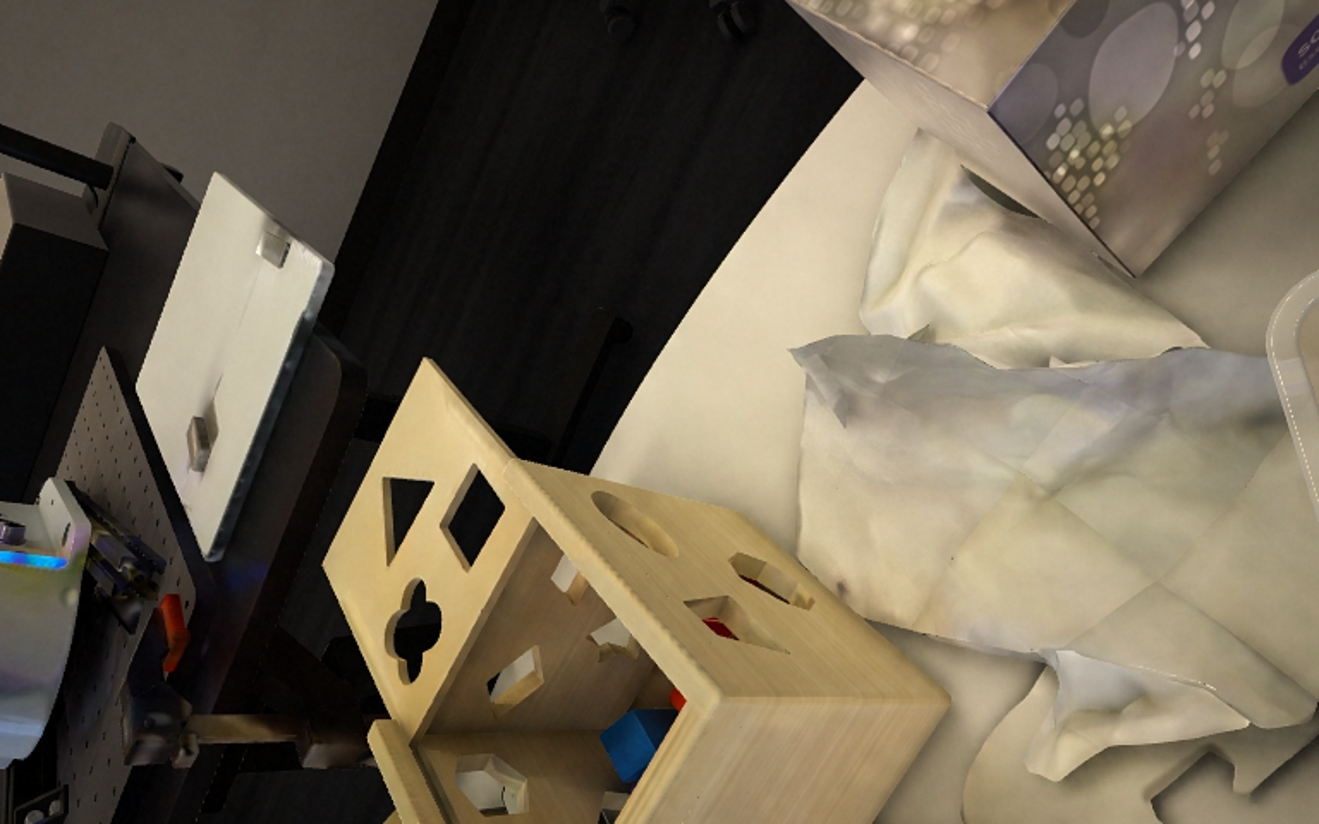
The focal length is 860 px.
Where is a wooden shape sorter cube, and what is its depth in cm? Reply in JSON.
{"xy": [777, 692], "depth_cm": 25.9}
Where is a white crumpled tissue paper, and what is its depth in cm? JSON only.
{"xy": [1208, 594], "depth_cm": 27.1}
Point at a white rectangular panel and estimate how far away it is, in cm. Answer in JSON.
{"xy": [249, 256], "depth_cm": 56.6}
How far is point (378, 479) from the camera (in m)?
0.430
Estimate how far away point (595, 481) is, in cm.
35.9
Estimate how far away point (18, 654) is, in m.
0.527
